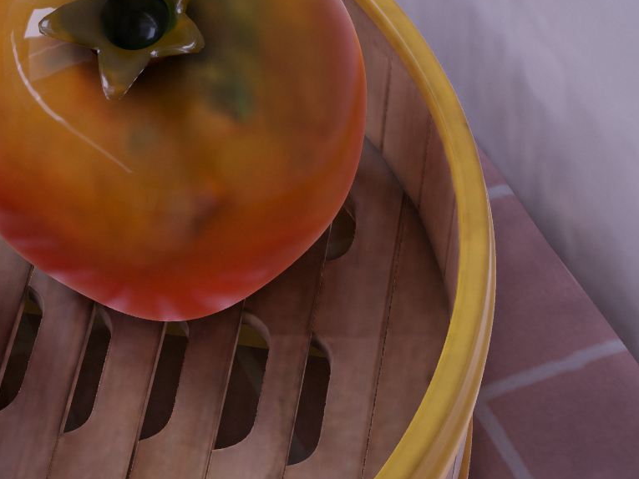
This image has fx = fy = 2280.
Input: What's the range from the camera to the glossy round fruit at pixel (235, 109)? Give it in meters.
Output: About 0.393 metres
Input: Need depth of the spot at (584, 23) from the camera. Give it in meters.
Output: About 0.456 metres
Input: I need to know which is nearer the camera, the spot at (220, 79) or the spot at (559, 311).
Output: The spot at (220, 79)
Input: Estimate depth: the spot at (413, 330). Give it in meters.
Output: About 0.444 metres
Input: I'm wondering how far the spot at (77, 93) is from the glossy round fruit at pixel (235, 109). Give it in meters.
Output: About 0.027 metres
